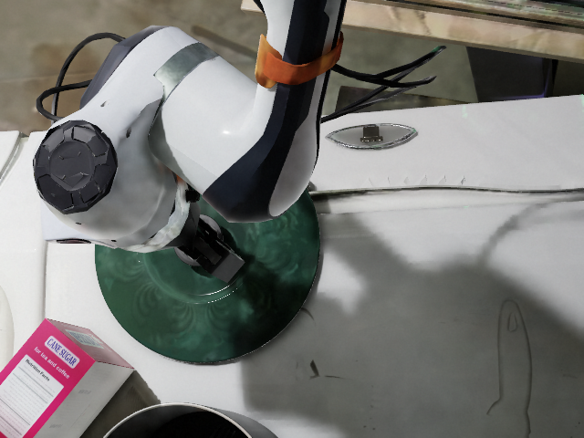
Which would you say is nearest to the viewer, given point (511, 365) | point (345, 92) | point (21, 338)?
point (511, 365)

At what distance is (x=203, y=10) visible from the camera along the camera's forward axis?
2.437 m

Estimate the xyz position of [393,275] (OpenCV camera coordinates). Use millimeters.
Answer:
(103, 57, 1359)

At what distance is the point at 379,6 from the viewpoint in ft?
5.135

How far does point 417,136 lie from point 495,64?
316 millimetres

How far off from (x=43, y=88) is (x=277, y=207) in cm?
152.8

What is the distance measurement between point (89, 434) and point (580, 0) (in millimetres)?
706

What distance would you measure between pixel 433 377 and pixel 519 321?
0.101 meters

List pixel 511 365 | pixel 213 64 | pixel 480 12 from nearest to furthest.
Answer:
1. pixel 213 64
2. pixel 511 365
3. pixel 480 12

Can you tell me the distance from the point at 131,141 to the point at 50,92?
0.240 m

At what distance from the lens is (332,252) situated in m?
1.376

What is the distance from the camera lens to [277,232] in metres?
1.370

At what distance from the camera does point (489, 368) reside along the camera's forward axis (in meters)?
1.325

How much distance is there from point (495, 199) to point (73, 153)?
53.4cm

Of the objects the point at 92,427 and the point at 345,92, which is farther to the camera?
the point at 345,92

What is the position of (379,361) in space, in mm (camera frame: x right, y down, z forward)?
(87, 143, 1348)

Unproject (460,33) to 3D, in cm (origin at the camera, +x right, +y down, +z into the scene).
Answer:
(19.2, -21.2, 154.0)

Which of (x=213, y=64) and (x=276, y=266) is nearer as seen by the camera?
(x=213, y=64)

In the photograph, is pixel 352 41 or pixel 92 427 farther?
pixel 352 41

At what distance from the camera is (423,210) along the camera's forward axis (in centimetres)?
137.2

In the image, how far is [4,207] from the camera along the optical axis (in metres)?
1.471

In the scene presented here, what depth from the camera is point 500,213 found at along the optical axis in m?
1.353

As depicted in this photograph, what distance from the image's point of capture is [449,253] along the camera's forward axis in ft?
4.435
